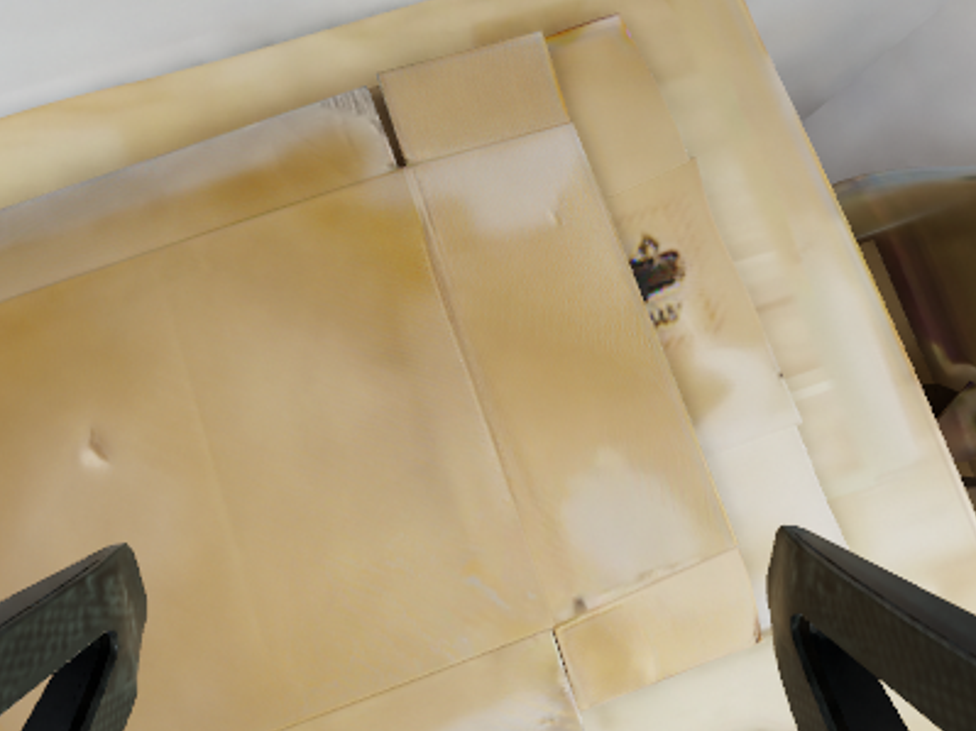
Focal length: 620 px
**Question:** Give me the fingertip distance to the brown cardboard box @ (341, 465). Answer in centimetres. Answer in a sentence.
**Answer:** From the end effector fingertips to the brown cardboard box @ (341, 465) it is 27.0 cm.

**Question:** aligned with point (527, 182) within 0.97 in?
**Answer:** No

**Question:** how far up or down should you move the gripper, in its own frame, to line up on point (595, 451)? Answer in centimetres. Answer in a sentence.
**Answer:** The up/down move of the end effector in its own frame that lines it up with point (595, 451) is 13.6 cm down.

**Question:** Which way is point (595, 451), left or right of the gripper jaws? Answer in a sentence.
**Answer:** To center on point (595, 451), the arm must translate right.

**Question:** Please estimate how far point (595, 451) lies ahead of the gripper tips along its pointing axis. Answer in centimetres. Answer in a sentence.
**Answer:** Moving straight along its axis, the tool tip reaches the level of point (595, 451) after 23.4 cm.

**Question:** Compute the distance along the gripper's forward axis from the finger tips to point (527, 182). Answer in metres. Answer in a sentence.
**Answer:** Looking down the gripper's axis, the fingertips are behind point (527, 182) by 0.318 m.

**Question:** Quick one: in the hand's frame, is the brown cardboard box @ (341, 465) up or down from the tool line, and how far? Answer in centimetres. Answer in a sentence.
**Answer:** The up/down offset of the brown cardboard box @ (341, 465) from the tool axis, in gripper coordinates, is 13.7 cm down.

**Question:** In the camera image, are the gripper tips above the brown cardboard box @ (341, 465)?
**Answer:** No.

